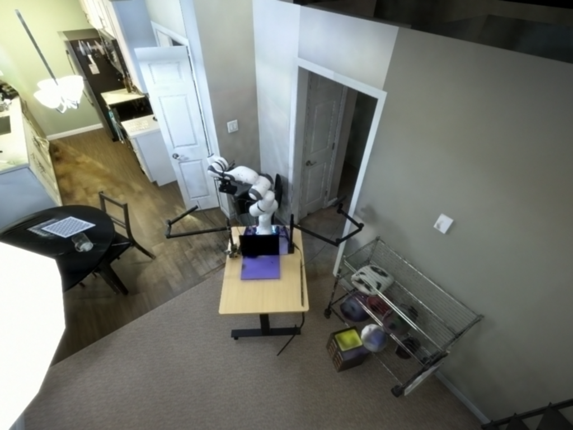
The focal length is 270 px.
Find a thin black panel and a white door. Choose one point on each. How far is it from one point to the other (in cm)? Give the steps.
Thin black panel: at (261, 251), depth ≈ 235.3 cm
White door: at (177, 95), depth ≈ 276.2 cm
Difference across the image ≈ 179.4 cm
Depth difference = 276.2 - 235.3 = 40.9 cm
Distance = sqrt(difference across the image^2 + depth difference^2) = sqrt(179.4^2 + 40.9^2) = 184.0 cm
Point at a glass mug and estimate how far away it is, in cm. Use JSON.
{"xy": [84, 246], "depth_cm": 237.5}
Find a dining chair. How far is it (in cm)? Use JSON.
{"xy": [120, 247], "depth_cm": 279.4}
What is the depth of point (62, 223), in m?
2.642
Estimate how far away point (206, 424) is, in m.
2.149
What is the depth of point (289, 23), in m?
2.103
